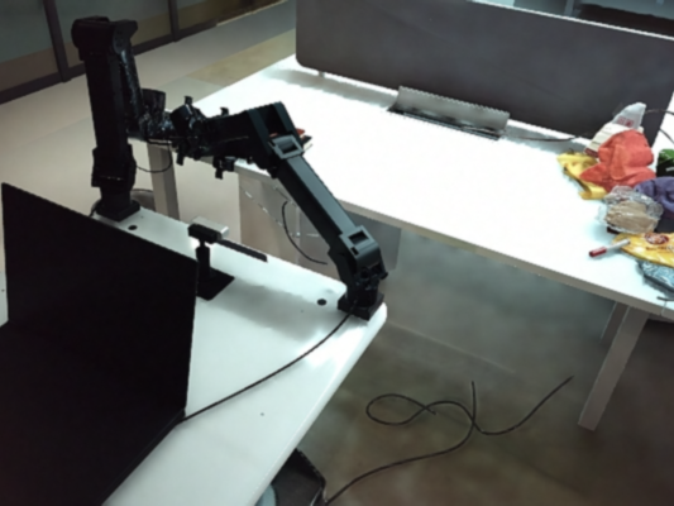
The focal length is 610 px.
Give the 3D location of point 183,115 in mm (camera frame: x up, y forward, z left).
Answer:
(310, 1396, 345)

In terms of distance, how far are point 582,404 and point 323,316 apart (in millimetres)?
1240

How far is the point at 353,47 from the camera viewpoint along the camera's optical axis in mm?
2041

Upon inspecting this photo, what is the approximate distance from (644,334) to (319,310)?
5.401 ft

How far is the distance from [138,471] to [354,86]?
1554mm

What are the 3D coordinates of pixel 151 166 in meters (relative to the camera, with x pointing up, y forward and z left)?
(0.254, 1.815, 0.545)

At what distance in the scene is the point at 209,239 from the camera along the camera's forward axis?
115.2 centimetres

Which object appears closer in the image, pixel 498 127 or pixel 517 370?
pixel 498 127

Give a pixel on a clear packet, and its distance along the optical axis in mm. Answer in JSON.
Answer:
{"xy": [617, 209], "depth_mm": 1405}

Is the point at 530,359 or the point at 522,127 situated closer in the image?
the point at 522,127

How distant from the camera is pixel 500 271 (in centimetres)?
255.1

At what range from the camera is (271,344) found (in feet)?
3.549

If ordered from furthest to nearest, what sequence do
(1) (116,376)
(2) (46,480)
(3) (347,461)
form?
(3) (347,461) → (1) (116,376) → (2) (46,480)

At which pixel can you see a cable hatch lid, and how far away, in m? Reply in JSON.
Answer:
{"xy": [491, 115], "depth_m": 1.890}

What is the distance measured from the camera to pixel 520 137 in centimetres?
184.6

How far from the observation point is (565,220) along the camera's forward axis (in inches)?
58.14

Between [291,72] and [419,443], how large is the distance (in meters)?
1.321

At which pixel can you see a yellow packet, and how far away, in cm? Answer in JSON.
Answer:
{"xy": [656, 249], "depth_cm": 136.8}

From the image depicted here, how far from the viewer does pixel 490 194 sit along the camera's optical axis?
156.0 cm

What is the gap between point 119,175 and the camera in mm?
1316
